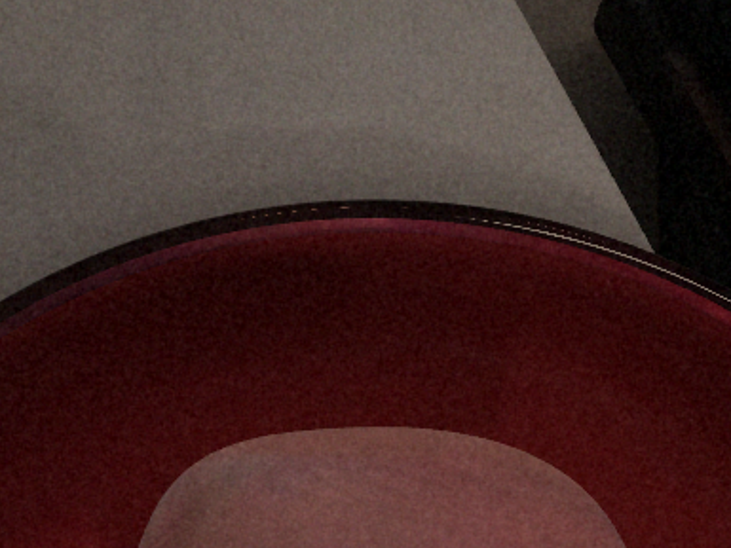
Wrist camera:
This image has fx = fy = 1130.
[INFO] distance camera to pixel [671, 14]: 0.609 m.
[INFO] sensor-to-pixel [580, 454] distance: 0.216 m.
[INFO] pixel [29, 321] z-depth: 0.190 m.
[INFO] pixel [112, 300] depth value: 0.194 m.
